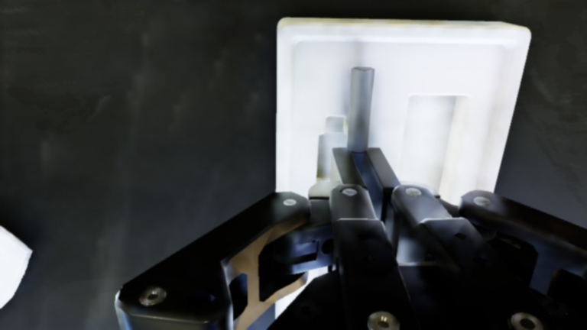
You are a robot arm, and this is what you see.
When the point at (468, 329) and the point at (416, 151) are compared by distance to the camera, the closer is the point at (468, 329).
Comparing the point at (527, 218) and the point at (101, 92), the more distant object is the point at (101, 92).
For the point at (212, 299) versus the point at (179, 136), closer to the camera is the point at (212, 299).
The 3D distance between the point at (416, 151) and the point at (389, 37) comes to 5.6 cm.
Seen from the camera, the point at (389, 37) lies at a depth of 15.1 cm.
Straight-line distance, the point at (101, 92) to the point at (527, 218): 16.0 cm.
